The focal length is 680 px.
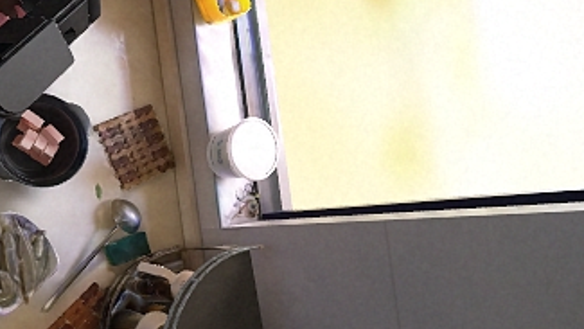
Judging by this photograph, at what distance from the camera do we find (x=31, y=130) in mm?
1323

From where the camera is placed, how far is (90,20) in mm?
1182

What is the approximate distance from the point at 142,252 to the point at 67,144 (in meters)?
0.28

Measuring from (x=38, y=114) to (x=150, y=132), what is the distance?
0.25 m

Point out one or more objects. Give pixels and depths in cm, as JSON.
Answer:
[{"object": "steel ladle", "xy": [124, 222], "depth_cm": 141.9}, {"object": "wooden trivet", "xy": [141, 150], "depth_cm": 150.3}, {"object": "reddish-brown trivet", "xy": [81, 319], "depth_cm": 138.4}, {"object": "white tub", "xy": [259, 155], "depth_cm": 139.7}]

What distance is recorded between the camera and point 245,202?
1481 mm

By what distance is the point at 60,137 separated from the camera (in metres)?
1.35

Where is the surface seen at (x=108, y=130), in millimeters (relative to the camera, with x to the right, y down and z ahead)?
(-411, -73, 1462)

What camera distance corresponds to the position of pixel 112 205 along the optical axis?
4.692 ft

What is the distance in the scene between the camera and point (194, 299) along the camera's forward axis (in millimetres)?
1223

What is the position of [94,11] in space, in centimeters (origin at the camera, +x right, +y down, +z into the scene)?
(-35.5, -26.6, 117.4)

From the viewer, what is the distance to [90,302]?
4.593ft

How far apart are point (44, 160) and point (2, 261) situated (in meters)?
0.22

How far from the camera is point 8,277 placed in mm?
1250
